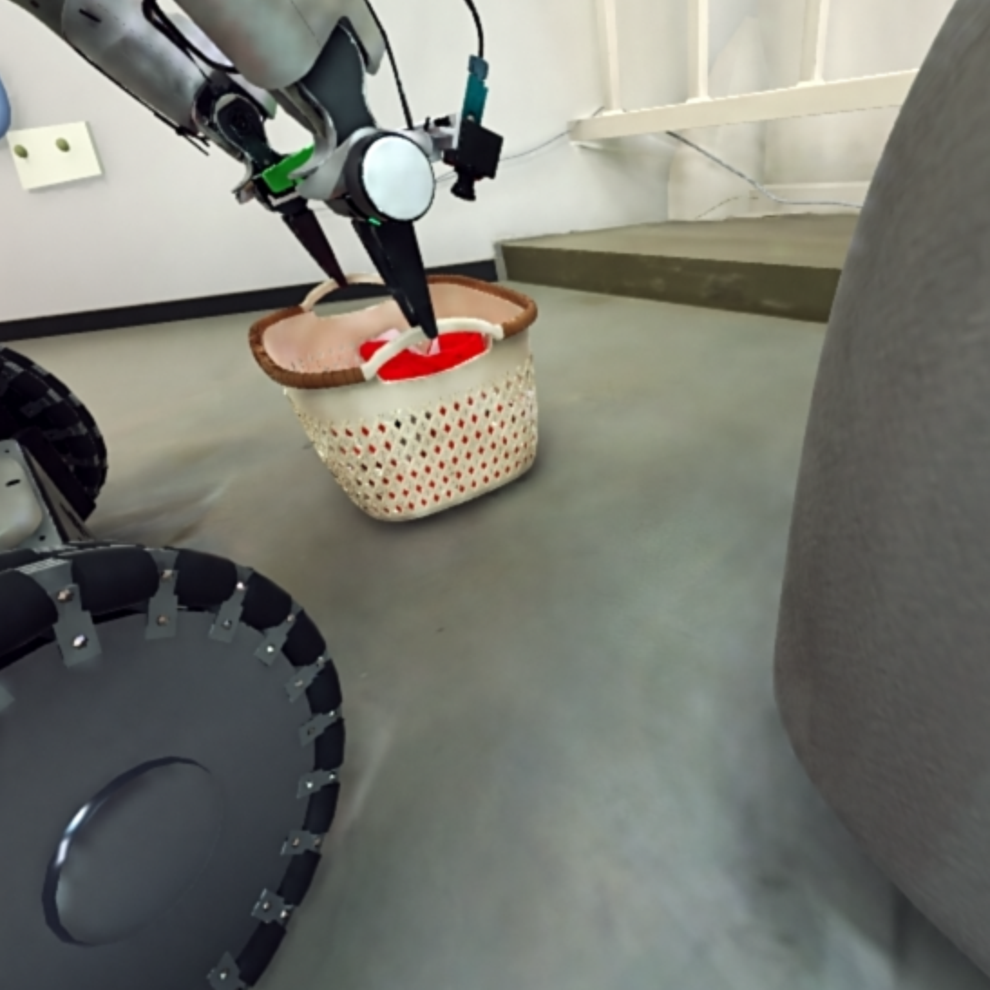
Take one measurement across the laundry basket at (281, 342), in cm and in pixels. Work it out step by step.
True size ≈ 20.6 cm
Edges: (289, 402), (535, 393)
Apparent size = √((535 - 289)² + (402 - 393)²) = 246 px
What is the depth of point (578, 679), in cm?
36.5
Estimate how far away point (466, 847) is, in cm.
28.9
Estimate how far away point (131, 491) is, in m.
0.671
